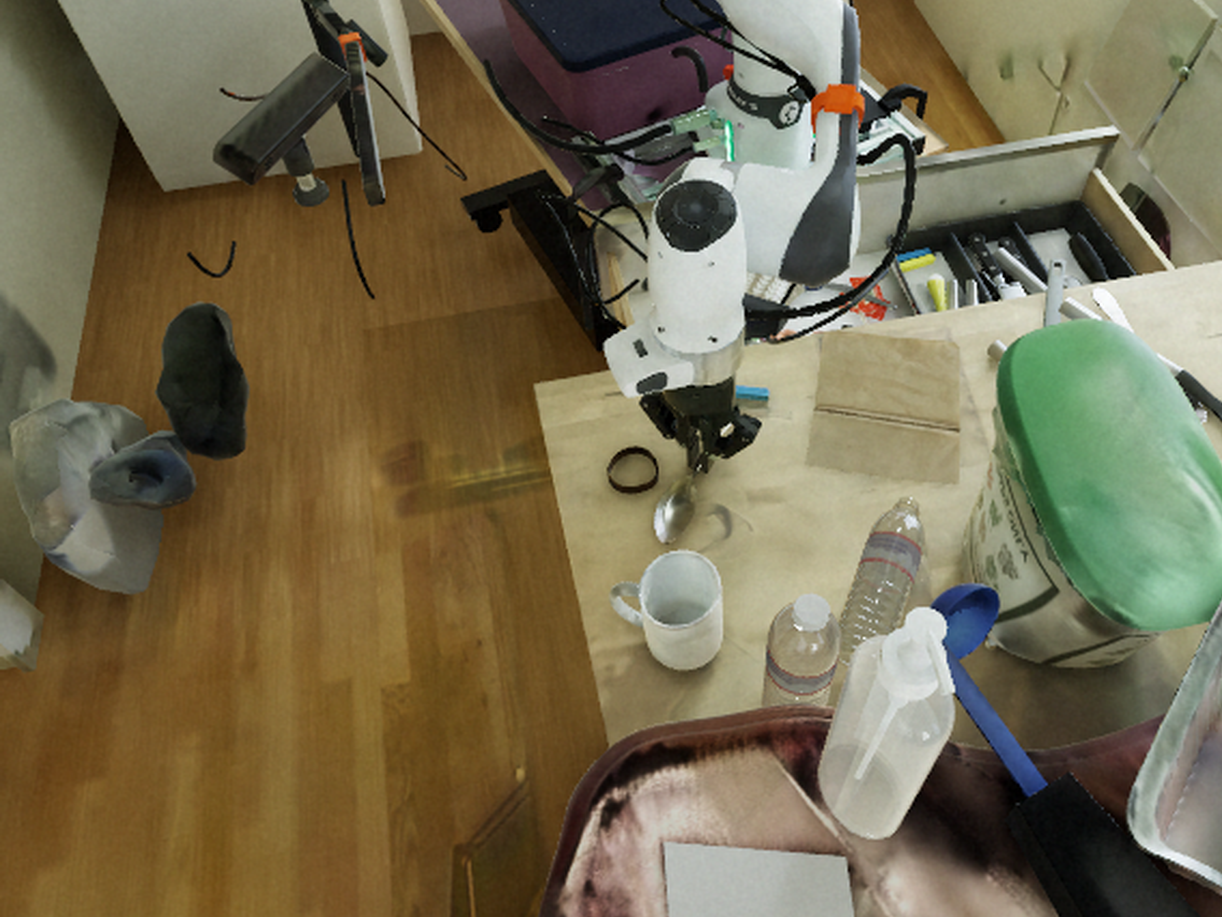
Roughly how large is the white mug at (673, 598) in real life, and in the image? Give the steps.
Real span ≈ 10.6 cm
Edges: (647, 568), (718, 650)
Apparent span = √((718 − 647)² + (650 − 568)²) = 108 px
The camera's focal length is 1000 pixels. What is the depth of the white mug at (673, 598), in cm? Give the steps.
Distance = focal length × real span / apparent span = 1000 × 10.6 / 108 = 98.1 cm
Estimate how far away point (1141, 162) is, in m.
2.245
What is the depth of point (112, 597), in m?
2.057
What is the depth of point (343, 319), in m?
2.507
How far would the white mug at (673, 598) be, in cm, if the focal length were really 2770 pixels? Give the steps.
Distance = focal length × real span / apparent span = 2770 × 10.6 / 108 = 271.9 cm
